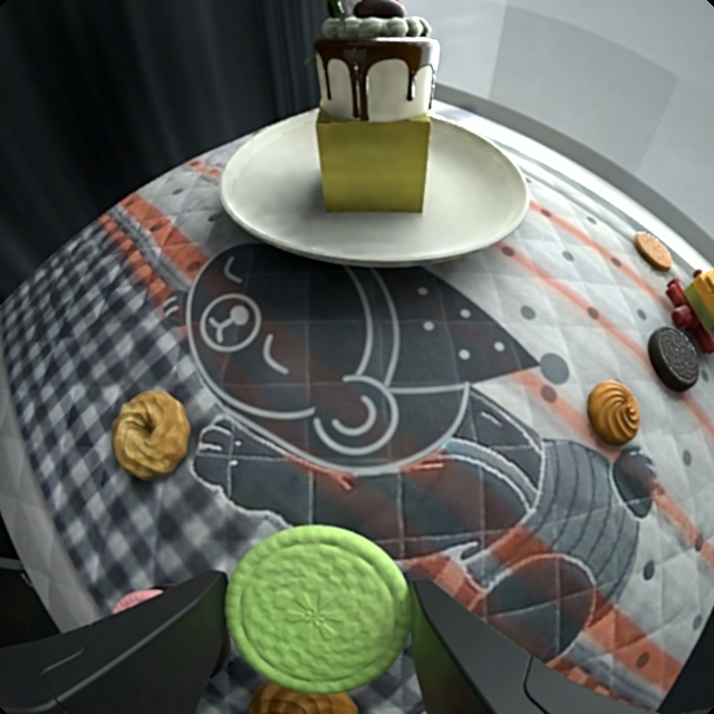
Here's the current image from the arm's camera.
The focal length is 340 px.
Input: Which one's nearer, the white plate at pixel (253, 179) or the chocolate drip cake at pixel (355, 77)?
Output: chocolate drip cake
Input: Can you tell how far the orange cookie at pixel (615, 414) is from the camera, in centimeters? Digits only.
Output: 12.4
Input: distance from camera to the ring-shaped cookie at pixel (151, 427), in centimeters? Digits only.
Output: 12.7
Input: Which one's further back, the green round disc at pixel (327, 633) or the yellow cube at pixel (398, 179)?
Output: yellow cube
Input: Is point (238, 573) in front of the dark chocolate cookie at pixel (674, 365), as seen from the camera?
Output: yes
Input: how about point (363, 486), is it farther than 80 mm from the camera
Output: yes
